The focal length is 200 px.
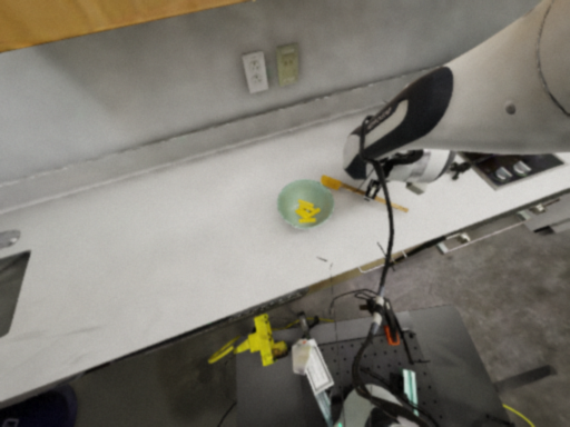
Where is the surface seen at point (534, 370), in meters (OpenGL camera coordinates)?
(1.414, -0.891, -1.111)

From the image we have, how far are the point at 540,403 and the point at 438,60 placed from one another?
1822 millimetres

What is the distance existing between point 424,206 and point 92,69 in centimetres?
102.0

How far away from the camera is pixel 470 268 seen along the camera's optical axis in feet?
4.520

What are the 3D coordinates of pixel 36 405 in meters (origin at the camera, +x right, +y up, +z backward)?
(-1.262, -0.974, -0.996)

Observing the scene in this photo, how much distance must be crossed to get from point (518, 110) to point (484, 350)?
5.589 ft

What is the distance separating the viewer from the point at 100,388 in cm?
118.0

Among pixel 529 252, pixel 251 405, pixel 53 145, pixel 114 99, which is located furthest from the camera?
pixel 529 252

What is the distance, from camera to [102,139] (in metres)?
0.650

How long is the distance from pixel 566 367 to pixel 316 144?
1888mm

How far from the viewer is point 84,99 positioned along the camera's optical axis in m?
0.546

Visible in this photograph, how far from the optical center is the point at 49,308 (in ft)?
1.843

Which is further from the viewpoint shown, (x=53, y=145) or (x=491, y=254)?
(x=491, y=254)

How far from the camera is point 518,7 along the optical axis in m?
0.737

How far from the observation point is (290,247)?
60.6cm

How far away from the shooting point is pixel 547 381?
1088mm

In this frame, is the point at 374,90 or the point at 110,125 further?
the point at 374,90
